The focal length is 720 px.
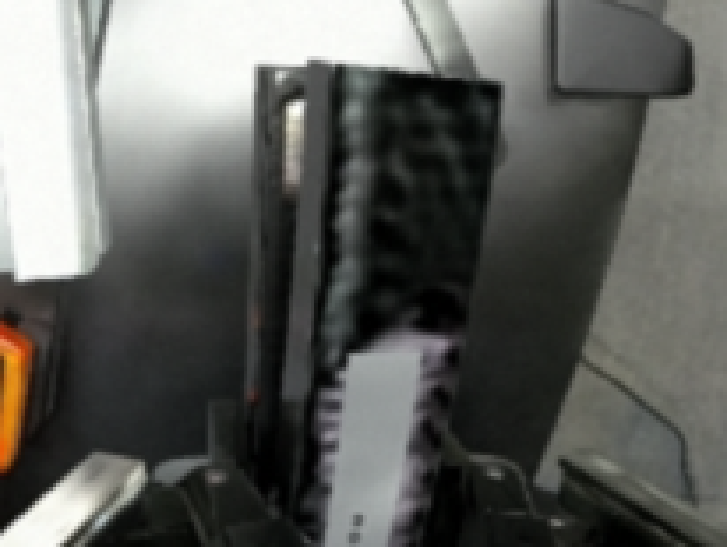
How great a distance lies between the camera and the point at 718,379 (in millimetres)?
1221

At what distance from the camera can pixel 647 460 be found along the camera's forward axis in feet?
4.005

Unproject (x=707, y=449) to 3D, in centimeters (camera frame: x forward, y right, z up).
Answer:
(125.3, 67.8, -30.2)

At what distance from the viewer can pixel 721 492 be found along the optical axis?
129.1 cm

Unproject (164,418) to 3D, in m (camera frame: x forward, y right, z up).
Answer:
(0.195, -0.056, -0.041)

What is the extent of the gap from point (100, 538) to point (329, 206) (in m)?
0.060

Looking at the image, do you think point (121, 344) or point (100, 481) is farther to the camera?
point (121, 344)

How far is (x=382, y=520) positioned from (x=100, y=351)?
103 millimetres

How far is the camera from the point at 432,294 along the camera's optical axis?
110 millimetres

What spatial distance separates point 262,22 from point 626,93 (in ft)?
0.345

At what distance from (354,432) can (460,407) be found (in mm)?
107

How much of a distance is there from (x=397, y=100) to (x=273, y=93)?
4.8 centimetres

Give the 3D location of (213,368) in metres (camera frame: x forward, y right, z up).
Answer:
(0.195, -0.042, -0.027)

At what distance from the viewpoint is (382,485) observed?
119 millimetres

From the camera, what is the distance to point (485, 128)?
10.3cm

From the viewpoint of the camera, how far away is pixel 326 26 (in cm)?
18.3

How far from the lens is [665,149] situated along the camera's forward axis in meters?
1.098

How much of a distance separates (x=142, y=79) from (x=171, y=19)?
0.018 meters

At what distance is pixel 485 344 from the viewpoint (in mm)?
213
